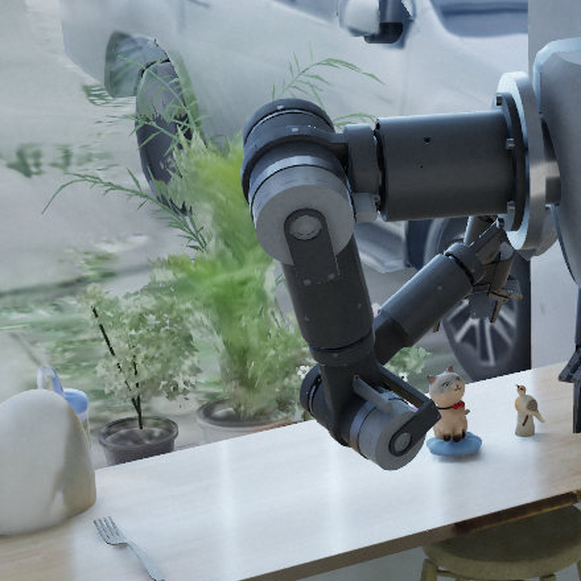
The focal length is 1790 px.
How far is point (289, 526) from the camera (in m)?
2.20
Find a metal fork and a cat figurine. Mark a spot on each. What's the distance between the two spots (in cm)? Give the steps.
Metal fork: pixel (156, 573), depth ≈ 208.0 cm
Cat figurine: pixel (449, 402), depth ≈ 235.8 cm
Difference in the image plane ≈ 39.0 cm
Depth difference = 235.8 - 208.0 = 27.8 cm
Total distance = sqrt(difference in the image plane^2 + depth difference^2) = sqrt(39.0^2 + 27.8^2) = 47.9 cm
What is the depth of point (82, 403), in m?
2.31
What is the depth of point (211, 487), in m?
2.32
